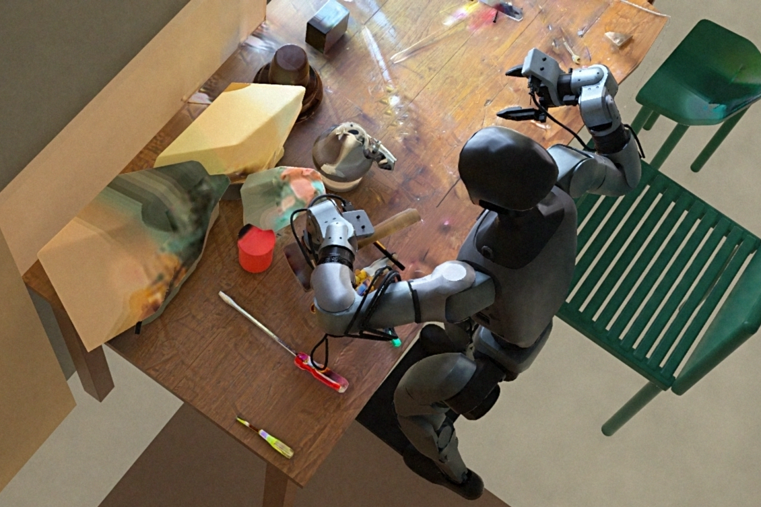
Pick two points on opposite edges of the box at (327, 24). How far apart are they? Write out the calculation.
Actual size ≈ 10.2 cm
Edges: (309, 44), (344, 7)
Apparent size = √((344 - 309)² + (44 - 7)²) = 51 px
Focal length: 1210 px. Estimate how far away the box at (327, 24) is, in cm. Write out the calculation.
Depth = focal length · actual size / apparent size = 1210 · 10.2 / 51 = 242.0 cm
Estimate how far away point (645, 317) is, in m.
2.569
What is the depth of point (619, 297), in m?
2.579
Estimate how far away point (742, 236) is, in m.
2.683
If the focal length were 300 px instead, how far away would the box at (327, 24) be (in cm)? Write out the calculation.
Depth = focal length · actual size / apparent size = 300 · 10.2 / 51 = 60.0 cm
